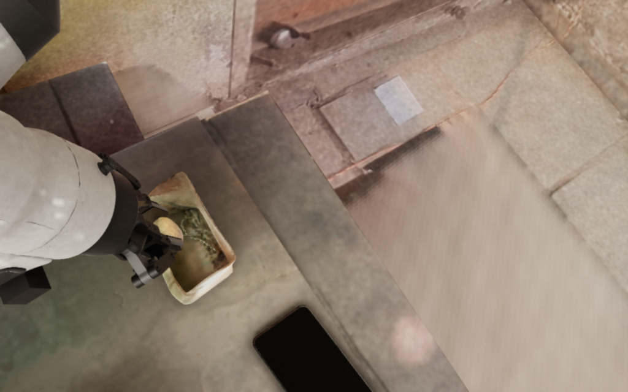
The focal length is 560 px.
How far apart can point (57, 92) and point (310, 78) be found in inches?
35.69

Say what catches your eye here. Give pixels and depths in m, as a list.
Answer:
- black phone (290, 351): 0.648 m

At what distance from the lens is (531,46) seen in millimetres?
2083

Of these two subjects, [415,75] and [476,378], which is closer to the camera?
[476,378]

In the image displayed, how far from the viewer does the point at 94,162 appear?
1.352ft

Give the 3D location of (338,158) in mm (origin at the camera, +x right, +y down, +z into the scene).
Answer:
(78, -116, 1757)

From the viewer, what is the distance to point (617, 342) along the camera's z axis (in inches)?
65.89

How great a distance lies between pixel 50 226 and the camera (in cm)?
36.7

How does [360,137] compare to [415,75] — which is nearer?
[360,137]

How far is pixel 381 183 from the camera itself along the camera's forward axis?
174.8cm

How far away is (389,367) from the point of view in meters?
0.675

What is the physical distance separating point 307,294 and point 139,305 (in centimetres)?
19.8

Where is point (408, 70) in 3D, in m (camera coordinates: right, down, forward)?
(0.325, -0.435, 1.941)

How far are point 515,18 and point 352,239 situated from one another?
1.726 meters

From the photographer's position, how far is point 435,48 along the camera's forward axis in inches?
78.80

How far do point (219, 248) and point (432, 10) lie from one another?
1668 mm

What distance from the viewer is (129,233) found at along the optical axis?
1.517 feet
